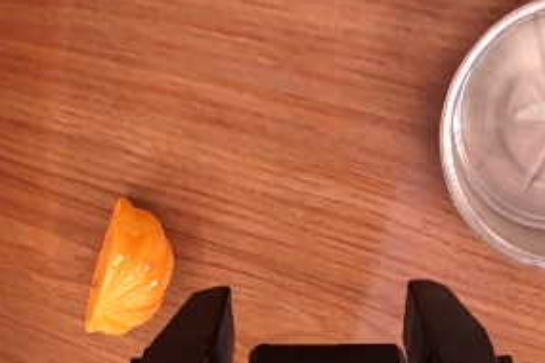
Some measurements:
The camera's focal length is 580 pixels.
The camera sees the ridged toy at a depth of 215 millimeters.
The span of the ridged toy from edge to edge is 30 millimeters.
